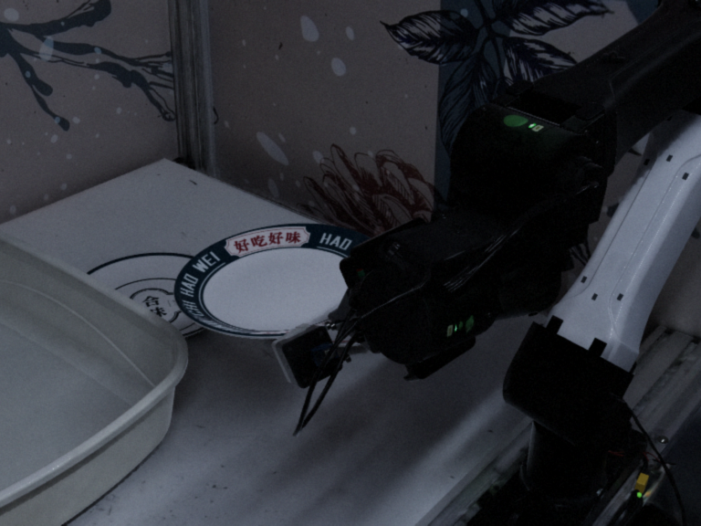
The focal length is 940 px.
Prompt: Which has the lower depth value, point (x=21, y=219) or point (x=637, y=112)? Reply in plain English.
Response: Depth-wise, of point (x=21, y=219) and point (x=637, y=112), the nearer is point (x=637, y=112).

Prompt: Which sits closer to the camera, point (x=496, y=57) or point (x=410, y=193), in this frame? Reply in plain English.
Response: Between point (x=410, y=193) and point (x=496, y=57), the nearer to the camera turns out to be point (x=496, y=57).

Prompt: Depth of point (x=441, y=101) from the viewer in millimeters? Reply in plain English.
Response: The depth of point (x=441, y=101) is 1082 mm.

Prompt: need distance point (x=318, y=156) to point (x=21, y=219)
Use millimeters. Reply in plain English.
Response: The distance from point (x=318, y=156) to point (x=21, y=219) is 386 mm.

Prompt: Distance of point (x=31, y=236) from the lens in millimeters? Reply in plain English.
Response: The camera sees point (x=31, y=236) at a depth of 1160 mm.

